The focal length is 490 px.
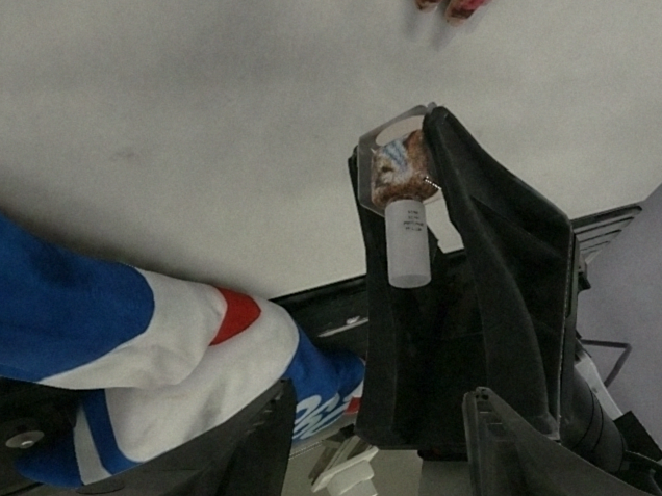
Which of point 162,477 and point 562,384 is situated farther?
point 562,384

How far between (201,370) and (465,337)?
243 millimetres

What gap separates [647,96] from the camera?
453mm

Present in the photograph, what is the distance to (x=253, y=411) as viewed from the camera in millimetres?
117

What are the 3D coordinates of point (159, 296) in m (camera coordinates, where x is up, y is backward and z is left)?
(-0.030, -0.295, 0.096)

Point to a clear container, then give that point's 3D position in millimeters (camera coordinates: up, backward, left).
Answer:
[406, 153], at (35, -188, -29)

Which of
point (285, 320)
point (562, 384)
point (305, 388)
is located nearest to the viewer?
point (562, 384)

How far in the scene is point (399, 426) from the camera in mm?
187

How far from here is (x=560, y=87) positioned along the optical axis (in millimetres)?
381

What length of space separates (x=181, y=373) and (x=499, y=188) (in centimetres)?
25.4

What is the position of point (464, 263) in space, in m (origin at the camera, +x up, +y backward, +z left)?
(-0.008, -0.244, -0.069)

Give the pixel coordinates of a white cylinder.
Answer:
[401,234]

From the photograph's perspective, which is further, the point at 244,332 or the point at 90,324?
the point at 244,332

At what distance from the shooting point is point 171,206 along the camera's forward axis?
304mm

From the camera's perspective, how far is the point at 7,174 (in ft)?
0.813

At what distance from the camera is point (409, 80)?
30.8 cm

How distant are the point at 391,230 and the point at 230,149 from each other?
0.139m

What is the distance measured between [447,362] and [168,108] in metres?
0.178

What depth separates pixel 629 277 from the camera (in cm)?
77.3
